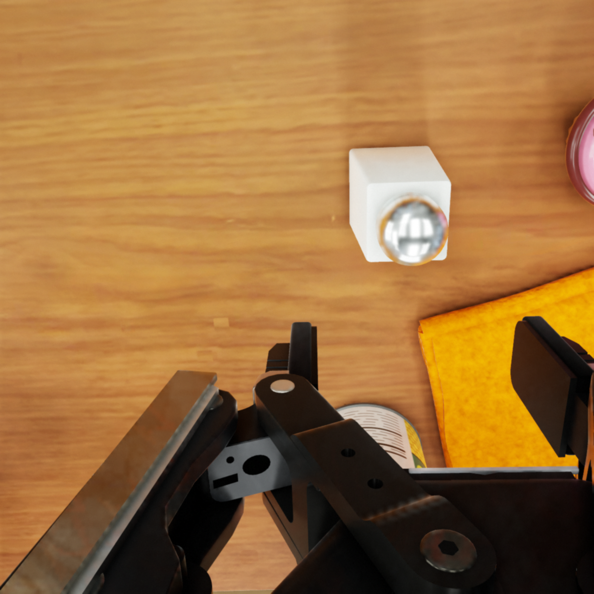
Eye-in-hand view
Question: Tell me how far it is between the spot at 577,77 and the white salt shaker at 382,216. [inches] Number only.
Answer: 4.7

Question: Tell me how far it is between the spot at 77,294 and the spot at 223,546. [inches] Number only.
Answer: 7.8

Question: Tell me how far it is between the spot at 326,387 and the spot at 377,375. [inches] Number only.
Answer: 1.1

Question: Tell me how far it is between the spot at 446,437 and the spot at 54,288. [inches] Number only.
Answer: 8.4

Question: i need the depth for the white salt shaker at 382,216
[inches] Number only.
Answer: 7.4

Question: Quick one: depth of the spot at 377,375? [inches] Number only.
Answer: 11.6

